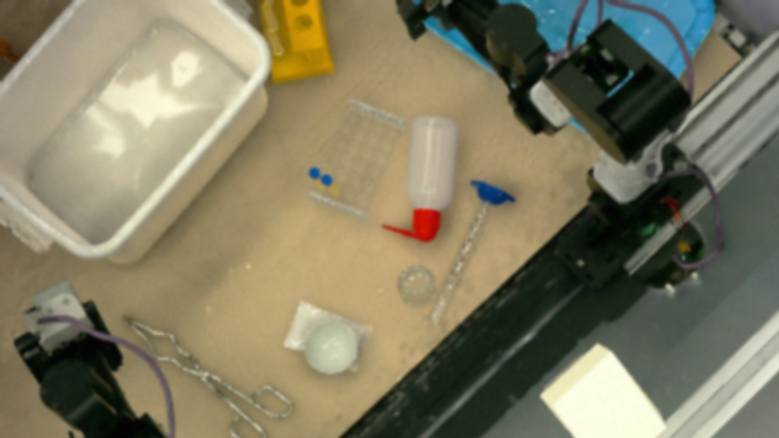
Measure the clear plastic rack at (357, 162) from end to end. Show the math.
Actual span ≈ 13.5 cm
Edge pixels: (335, 209), (379, 108)
Span in pixels = √((379 − 335)² + (209 − 108)²) = 110 px
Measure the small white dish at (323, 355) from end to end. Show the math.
Actual span ≈ 6.6 cm
Edge pixels: (303, 347), (358, 347)
Span in pixels = 358 − 303 = 55 px
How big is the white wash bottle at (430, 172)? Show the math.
Actual span ≈ 11.2 cm
Edge pixels: (427, 208), (436, 115)
Span in pixels = √((436 − 427)² + (208 − 115)²) = 93 px
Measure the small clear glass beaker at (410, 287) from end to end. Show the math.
Actual span ≈ 4.6 cm
Edge pixels: (397, 287), (436, 287)
Span in pixels = 436 − 397 = 39 px
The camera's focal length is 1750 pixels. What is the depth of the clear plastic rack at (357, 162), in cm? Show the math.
Distance = focal length × actual span / span in pixels = 1750 × 13.5 / 110 = 214.8 cm
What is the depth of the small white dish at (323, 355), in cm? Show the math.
Distance = focal length × actual span / span in pixels = 1750 × 6.6 / 55 = 210.0 cm
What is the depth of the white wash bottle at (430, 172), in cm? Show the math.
Distance = focal length × actual span / span in pixels = 1750 × 11.2 / 93 = 210.8 cm
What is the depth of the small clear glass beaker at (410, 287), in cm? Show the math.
Distance = focal length × actual span / span in pixels = 1750 × 4.6 / 39 = 206.4 cm
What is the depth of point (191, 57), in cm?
218.4
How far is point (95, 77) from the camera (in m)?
2.157
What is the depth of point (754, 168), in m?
2.133
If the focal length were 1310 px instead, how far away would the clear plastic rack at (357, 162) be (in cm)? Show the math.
Distance = focal length × actual span / span in pixels = 1310 × 13.5 / 110 = 160.8 cm
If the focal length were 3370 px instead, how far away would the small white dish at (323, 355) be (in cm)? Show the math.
Distance = focal length × actual span / span in pixels = 3370 × 6.6 / 55 = 404.4 cm
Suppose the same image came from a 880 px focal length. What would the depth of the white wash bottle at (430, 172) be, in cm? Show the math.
Distance = focal length × actual span / span in pixels = 880 × 11.2 / 93 = 106.0 cm
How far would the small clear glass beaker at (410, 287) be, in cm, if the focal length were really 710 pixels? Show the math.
Distance = focal length × actual span / span in pixels = 710 × 4.6 / 39 = 83.7 cm
